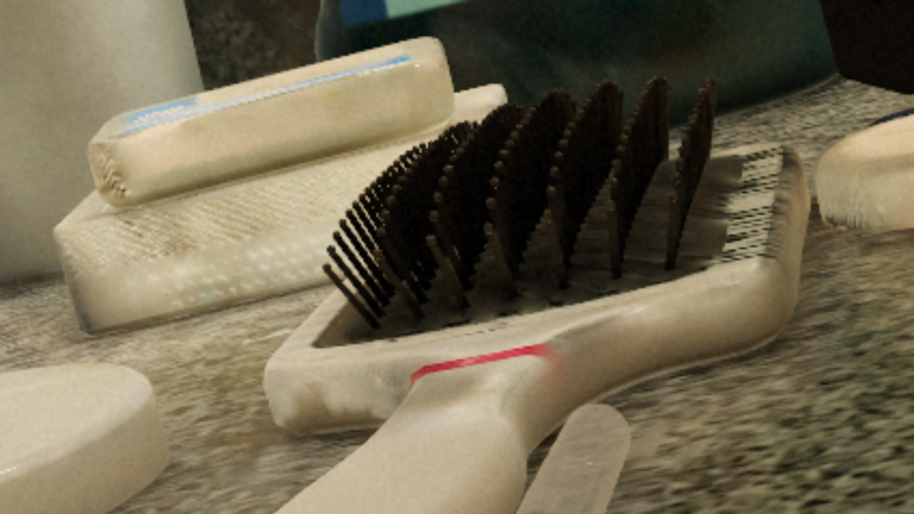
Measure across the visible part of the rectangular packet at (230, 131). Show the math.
Physical span ≈ 7.7 cm
Opposite edges: (90, 167), (451, 77)
Span in the image = √((451 - 90)² + (167 - 77)²) = 372 px
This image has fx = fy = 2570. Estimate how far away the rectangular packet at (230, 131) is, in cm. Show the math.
Distance = focal length × physical span / span in the image = 2570 × 7.7 / 372 = 53.2 cm
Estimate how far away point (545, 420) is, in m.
0.365
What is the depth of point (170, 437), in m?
0.434
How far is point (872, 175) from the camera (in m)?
0.445
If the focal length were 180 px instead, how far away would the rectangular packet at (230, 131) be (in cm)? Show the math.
Distance = focal length × physical span / span in the image = 180 × 7.7 / 372 = 3.7 cm
